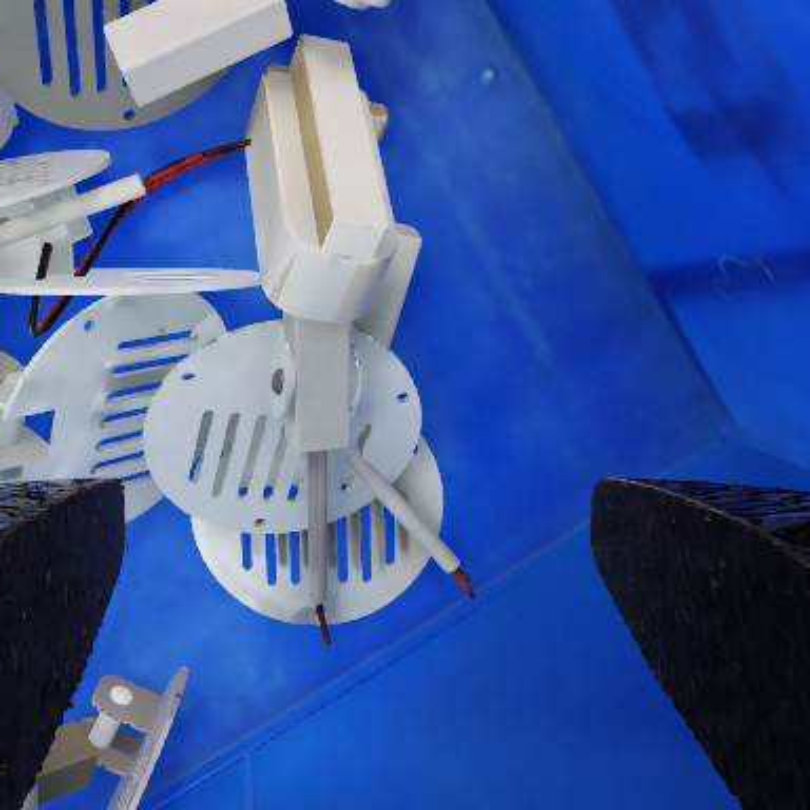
You're trying to reach the white fixture at (x=39, y=256). Move left or right? Tell me briefly.
I'd say left.
Forward gap along the gripper's axis between gripper tips and the white fixture at (x=39, y=256)? Tell me briefly.
Still 0.117 metres.
left/right + up/down from the tool axis to the plastic component at (x=309, y=353)
Tell me briefly.
Translate 0.006 metres to the left and 0.004 metres up.
In this image, is the spot at pixel (x=256, y=20) less than 0.21 metres from the tips of the fingers?
Yes.
In the wrist cam, what up/down offset separates the end effector's pointing axis from the white fixture at (x=39, y=256)? Tell me briefly.
0.026 metres up.
State the gripper-frame displacement from the fingertips to the spot at pixel (x=610, y=121). Reply in plain English.
0.069 metres to the right, 0.059 metres up and 0.129 metres forward in the gripper frame.
For alignment with the spot at pixel (x=798, y=467), what lateral step should the arm take? Tell me briefly.
Maybe 0.122 metres to the right.
